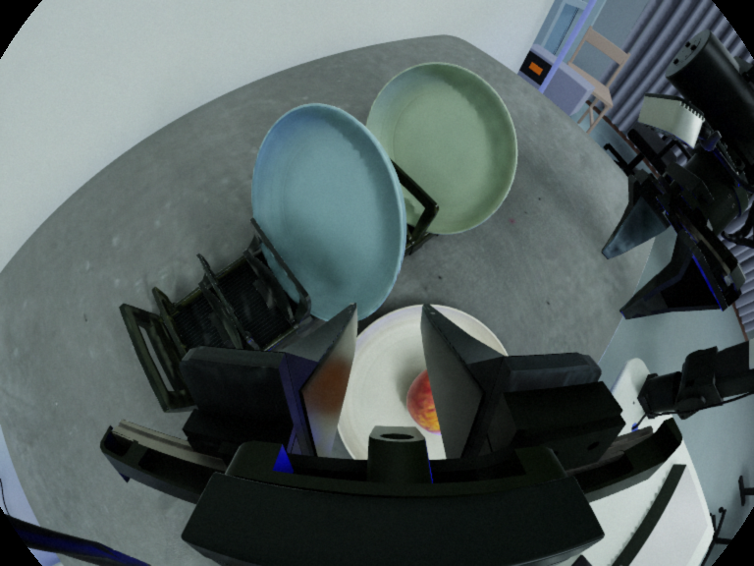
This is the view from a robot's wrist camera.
Reaching the spot at pixel x=228, y=325 means the fingers travel 16.3 centimeters to the left, 8.9 centimeters down and 11.6 centimeters forward.
The along-axis distance from the fingertips to the black plate rack located at x=240, y=311 works out to 14.1 centimeters.
Looking down the gripper's axis, the fingertips are behind the spot at pixel x=546, y=200 by 34.5 centimeters.
To be in line with the black plate rack located at x=240, y=311, the fingertips should slide 16.0 centimeters to the left.
I need to move sideways to line up with the spot at pixel x=546, y=200, and the move is 27.0 centimeters to the right.
The hand-frame displacement from the fingertips to the spot at pixel x=124, y=317 is 25.2 centimeters to the left, 5.2 centimeters down and 5.9 centimeters forward.
